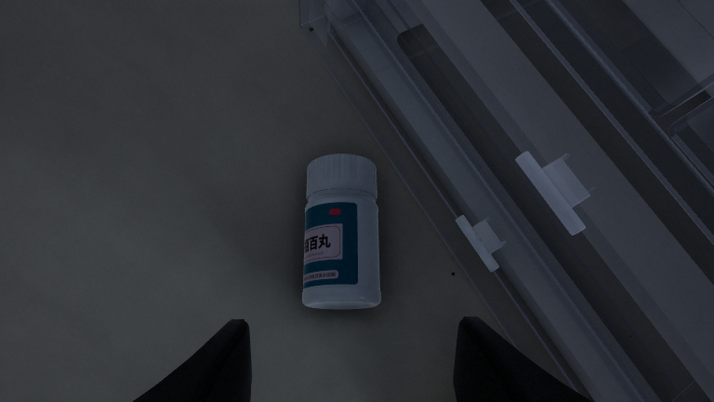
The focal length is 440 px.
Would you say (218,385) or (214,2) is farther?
(214,2)

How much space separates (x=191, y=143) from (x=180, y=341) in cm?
10.4

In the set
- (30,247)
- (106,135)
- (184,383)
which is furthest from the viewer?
(106,135)

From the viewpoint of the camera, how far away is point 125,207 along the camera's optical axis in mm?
228

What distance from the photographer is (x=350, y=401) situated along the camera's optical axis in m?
0.21

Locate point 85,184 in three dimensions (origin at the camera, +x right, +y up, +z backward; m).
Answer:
(-0.141, 0.008, -0.230)

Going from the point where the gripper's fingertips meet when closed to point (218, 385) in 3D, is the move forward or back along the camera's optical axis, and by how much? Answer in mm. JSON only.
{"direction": "back", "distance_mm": 31}

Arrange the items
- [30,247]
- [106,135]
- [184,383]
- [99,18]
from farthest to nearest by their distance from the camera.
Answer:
[99,18] → [106,135] → [30,247] → [184,383]

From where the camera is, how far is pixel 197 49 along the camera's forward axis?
265 mm

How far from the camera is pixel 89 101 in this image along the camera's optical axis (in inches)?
9.66

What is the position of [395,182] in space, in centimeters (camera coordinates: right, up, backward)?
(2.2, 1.0, -25.1)

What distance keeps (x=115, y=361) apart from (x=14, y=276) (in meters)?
0.07

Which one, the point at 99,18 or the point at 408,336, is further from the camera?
the point at 99,18

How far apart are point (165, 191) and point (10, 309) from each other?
86 millimetres

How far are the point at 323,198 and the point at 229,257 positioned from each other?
0.06m

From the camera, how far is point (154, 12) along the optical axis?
0.27m

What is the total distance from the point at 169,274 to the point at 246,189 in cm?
5.7

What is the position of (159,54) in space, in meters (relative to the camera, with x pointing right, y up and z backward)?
(-0.116, 0.086, -0.261)

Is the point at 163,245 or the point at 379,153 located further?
the point at 379,153

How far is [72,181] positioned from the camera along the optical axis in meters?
0.23

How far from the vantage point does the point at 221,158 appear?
0.24 m

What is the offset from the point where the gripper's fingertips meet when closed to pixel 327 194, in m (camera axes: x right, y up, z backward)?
(-0.013, 0.044, -0.084)

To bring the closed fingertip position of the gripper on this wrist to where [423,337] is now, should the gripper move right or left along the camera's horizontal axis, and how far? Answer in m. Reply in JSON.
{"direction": "right", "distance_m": 0.035}

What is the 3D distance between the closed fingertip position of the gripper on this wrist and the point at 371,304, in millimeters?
84

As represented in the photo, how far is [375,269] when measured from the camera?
20.3 centimetres

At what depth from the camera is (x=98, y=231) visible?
0.730 feet

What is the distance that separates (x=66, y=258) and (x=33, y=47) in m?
0.13
